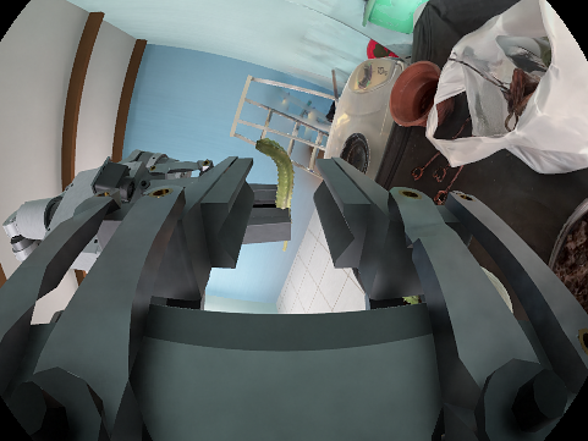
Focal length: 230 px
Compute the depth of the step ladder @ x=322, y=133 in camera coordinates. 1816 mm.
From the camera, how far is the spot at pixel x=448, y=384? 14 mm.
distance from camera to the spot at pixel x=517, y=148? 156 mm.
